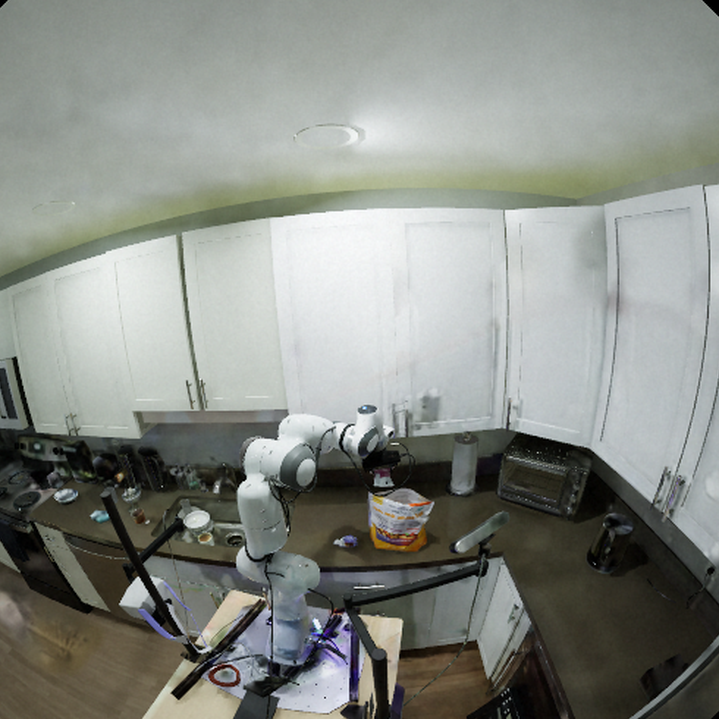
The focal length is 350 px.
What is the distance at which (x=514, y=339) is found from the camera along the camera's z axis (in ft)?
4.280

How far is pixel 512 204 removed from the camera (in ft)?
4.908

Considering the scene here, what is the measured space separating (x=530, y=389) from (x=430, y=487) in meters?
0.793

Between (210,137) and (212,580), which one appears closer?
(210,137)

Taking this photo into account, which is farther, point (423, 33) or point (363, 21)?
point (423, 33)

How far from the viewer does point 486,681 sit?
1.212 metres

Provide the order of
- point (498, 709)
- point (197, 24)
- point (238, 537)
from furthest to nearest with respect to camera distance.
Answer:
point (238, 537) > point (498, 709) > point (197, 24)

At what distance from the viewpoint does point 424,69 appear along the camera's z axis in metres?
0.502

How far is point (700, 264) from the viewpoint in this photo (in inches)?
21.78

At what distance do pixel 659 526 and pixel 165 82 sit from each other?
2059mm

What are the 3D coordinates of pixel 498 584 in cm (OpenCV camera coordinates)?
(63.5, 102.1, 126.0)

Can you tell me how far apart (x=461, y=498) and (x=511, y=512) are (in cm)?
27.7

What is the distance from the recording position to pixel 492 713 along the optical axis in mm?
867

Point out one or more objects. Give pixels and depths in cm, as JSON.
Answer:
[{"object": "toaster oven", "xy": [528, 489], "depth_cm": 143.6}, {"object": "cabinet door", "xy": [656, 404], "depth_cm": 77.7}, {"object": "wall cupboard door", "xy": [449, 294], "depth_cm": 129.6}]

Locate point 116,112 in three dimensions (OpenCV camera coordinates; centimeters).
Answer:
(-49.9, -51.4, 46.2)

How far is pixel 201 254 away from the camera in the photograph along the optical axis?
1270 mm

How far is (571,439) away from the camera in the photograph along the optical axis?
1190 millimetres

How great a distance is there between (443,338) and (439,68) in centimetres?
98.6
